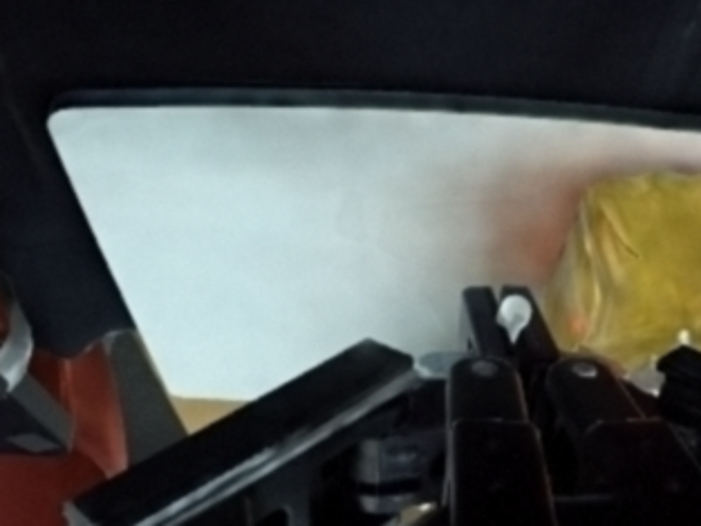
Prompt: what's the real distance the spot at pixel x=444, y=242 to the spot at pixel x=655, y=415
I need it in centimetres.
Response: It comes to 11.5 centimetres.

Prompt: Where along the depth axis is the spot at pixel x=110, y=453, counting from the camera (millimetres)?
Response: Around 916 millimetres.

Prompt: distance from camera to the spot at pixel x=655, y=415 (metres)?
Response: Roughly 0.121 metres.

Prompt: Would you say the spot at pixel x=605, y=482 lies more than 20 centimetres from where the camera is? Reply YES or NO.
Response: NO.

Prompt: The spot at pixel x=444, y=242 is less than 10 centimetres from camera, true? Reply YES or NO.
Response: NO.

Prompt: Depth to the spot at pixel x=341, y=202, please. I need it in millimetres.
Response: Its depth is about 212 millimetres.

